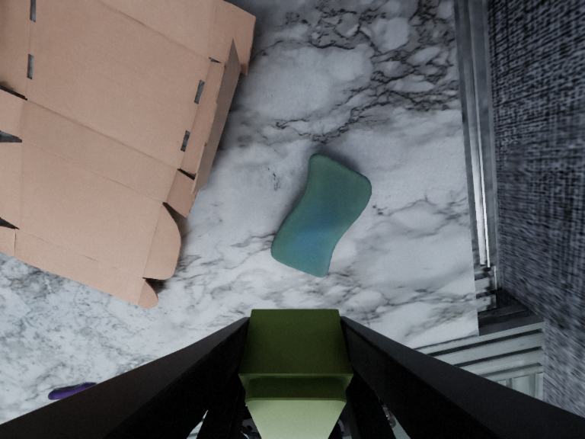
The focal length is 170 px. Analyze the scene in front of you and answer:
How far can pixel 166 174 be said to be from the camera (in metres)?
0.174

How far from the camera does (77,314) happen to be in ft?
0.750

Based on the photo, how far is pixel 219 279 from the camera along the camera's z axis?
8.27 inches

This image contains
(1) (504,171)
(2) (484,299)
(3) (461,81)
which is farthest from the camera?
(2) (484,299)

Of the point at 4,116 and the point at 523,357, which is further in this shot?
the point at 523,357

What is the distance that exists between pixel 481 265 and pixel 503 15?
0.862ft

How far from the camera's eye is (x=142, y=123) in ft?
0.536

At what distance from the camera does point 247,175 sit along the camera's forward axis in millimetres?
177

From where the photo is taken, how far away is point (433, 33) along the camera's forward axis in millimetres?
143

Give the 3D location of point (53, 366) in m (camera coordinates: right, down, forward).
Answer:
(-0.353, 0.218, 0.256)

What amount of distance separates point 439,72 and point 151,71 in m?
0.251

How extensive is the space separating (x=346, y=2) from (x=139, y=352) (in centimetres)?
45.8

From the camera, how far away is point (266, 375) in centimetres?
4.7

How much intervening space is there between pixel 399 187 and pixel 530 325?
0.255 meters

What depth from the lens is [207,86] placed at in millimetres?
153

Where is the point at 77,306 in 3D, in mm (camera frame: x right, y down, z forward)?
(-280, 112, 225)

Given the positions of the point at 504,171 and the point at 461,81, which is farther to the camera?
the point at 504,171
